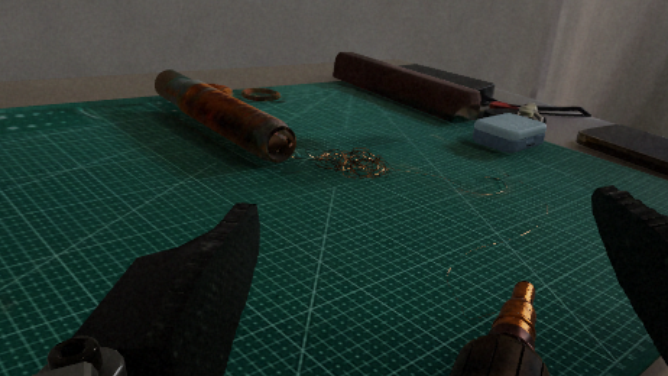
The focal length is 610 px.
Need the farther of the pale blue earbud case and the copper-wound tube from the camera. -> pale blue earbud case
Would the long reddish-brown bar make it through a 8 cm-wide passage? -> Yep.
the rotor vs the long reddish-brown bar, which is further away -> long reddish-brown bar
